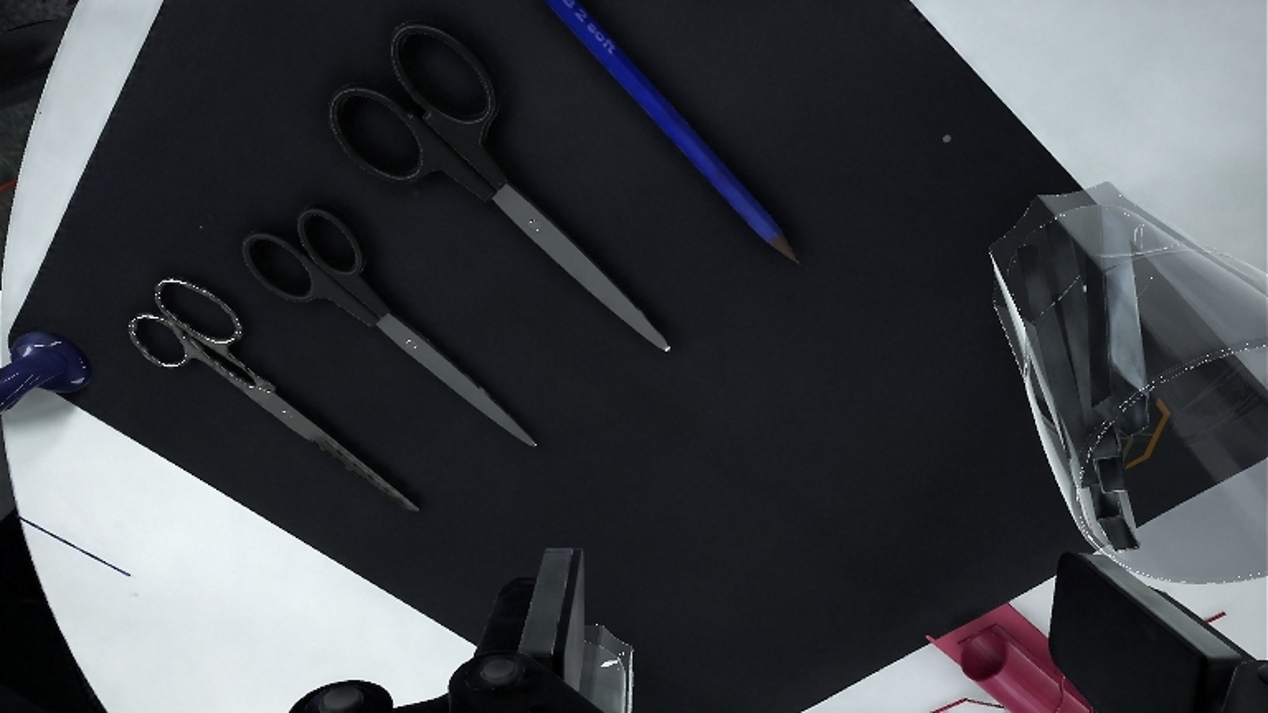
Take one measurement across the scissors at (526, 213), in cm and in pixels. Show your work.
Physical span ≈ 13.1 cm
Opposite edges: (419, 109), (668, 351)
Apparent span = √((668 - 419)² + (351 - 109)²) = 347 px
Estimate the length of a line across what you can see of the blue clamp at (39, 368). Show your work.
Physical span ≈ 2.8 cm
Opposite edges: (28, 333), (46, 391)
Apparent span = √((46 - 28)² + (391 - 333)²) = 61 px
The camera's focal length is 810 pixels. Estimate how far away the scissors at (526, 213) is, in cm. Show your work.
Distance from the camera = focal length · physical span / apparent span = 810 · 13.1 / 347 = 30.6 cm
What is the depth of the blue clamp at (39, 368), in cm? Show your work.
Distance from the camera = focal length · physical span / apparent span = 810 · 2.8 / 61 = 37.2 cm
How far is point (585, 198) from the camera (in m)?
0.304
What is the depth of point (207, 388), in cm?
37.3
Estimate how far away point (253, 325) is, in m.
0.351
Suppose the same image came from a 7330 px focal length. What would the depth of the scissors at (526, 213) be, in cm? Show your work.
Distance from the camera = focal length · physical span / apparent span = 7330 · 13.1 / 347 = 276.7 cm
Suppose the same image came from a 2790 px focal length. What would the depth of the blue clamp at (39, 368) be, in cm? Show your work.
Distance from the camera = focal length · physical span / apparent span = 2790 · 2.8 / 61 = 128.1 cm
